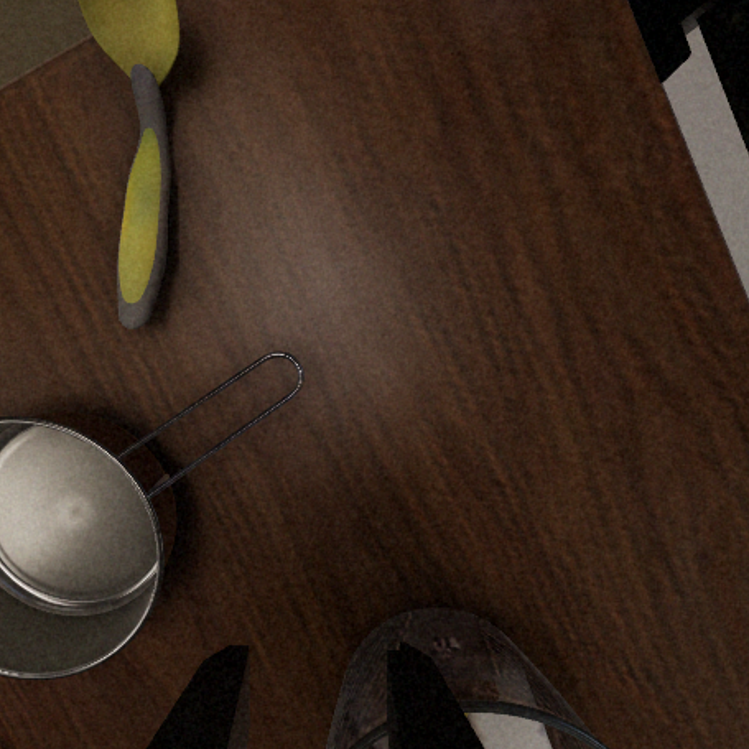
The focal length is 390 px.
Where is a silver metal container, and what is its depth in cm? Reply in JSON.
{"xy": [81, 519], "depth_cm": 17.1}
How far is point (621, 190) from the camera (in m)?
0.15
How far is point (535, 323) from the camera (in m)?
0.16
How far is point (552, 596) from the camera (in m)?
0.17
